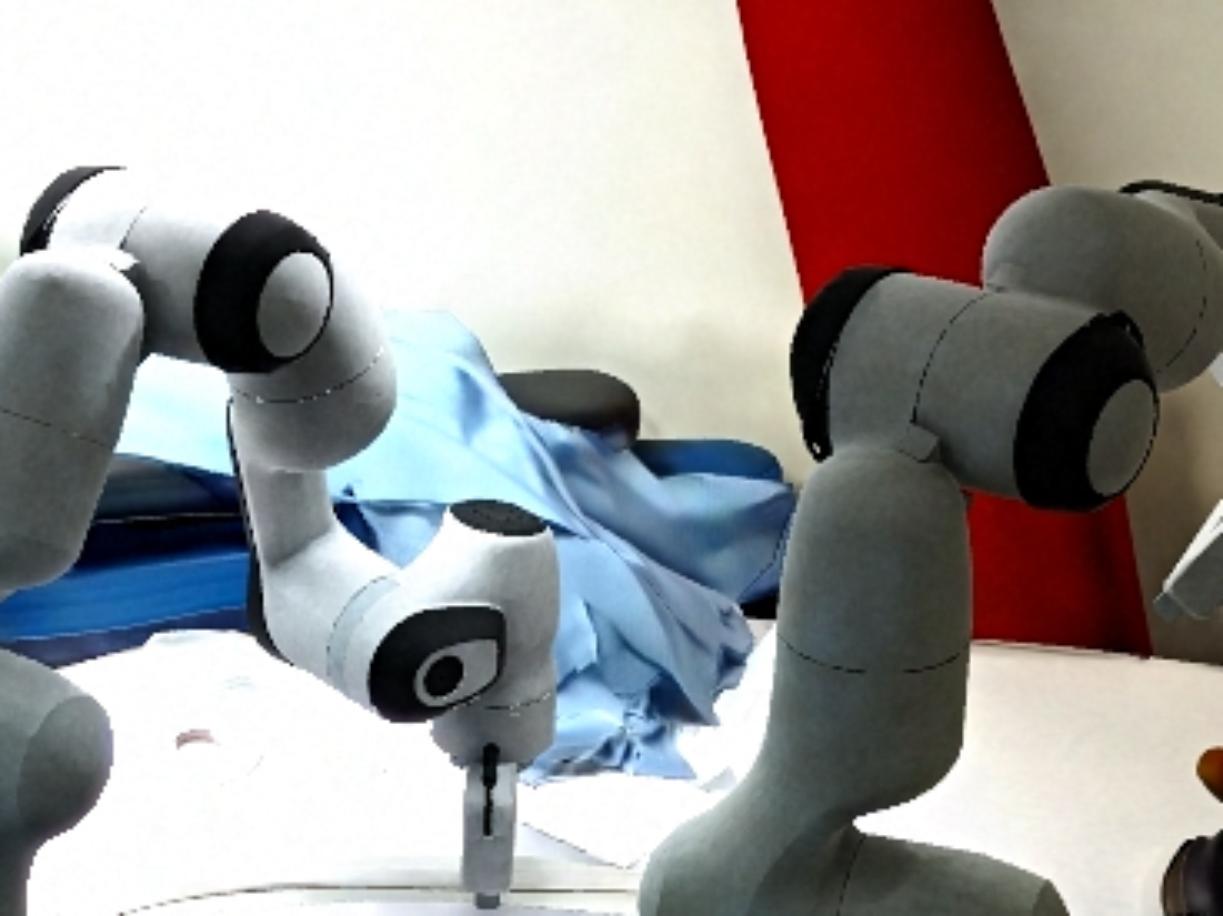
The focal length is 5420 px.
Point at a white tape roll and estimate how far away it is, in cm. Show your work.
Location: (161, 741)
Endpoints: (140, 749), (262, 749)
Size in pixels = 262 − 140 = 122 px
True size ≈ 9.0 cm
Distance from the camera = focal length × true size ÷ size in pixels = 5420 × 9.0 ÷ 122 = 399.8 cm
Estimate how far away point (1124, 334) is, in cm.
302.0
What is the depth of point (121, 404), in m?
3.35
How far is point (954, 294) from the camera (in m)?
3.04
